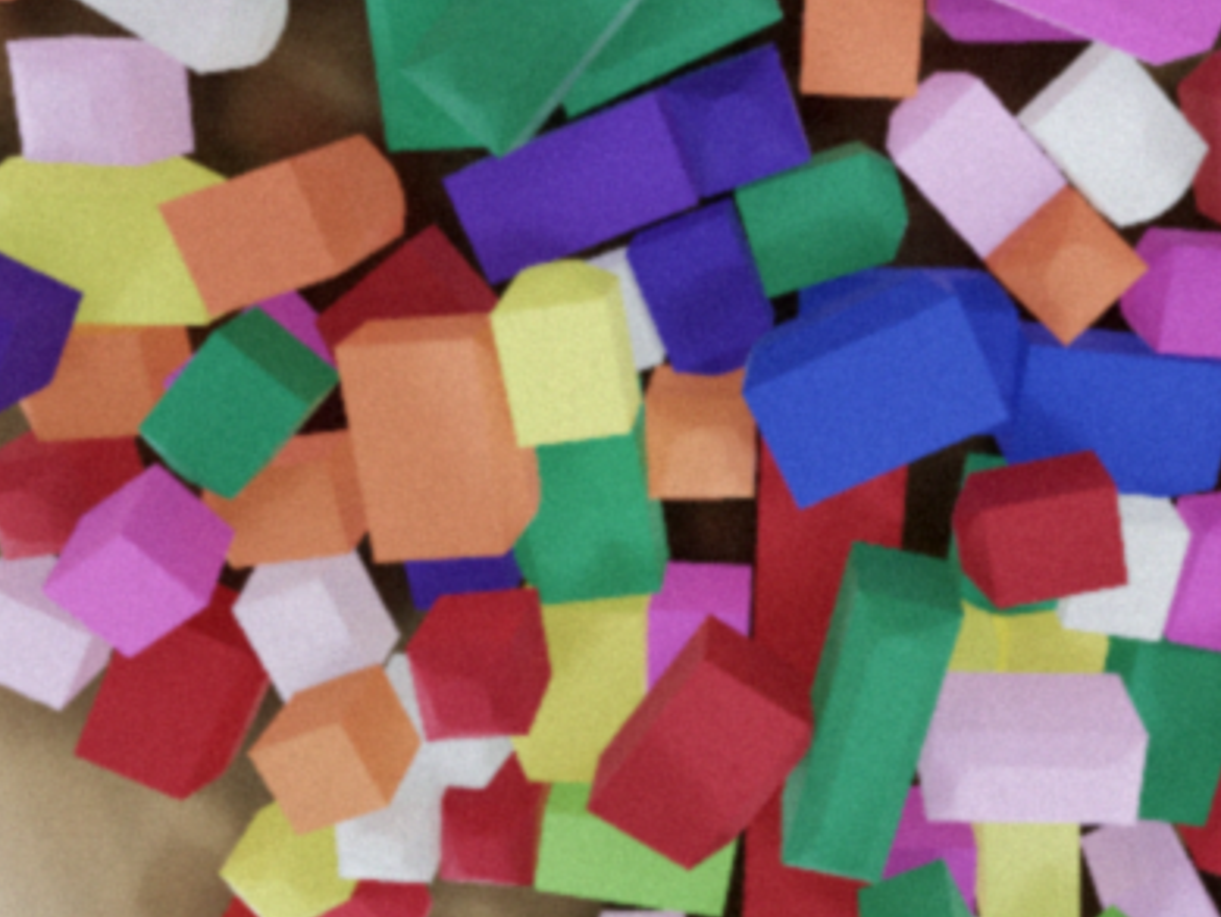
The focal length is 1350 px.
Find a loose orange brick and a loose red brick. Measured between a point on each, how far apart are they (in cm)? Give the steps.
Loose orange brick: pixel (339, 721), depth ≈ 10.1 cm
Loose red brick: pixel (649, 790), depth ≈ 10.3 cm
Offset across the image ≈ 2.4 cm
Depth offset = 10.3 - 10.1 = 0.2 cm
Distance = sqrt(offset across the image^2 + depth offset^2) = sqrt(2.4^2 + 0.2^2) = 2.4 cm
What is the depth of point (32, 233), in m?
0.10
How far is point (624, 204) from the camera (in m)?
0.10
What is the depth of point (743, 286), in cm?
9.9
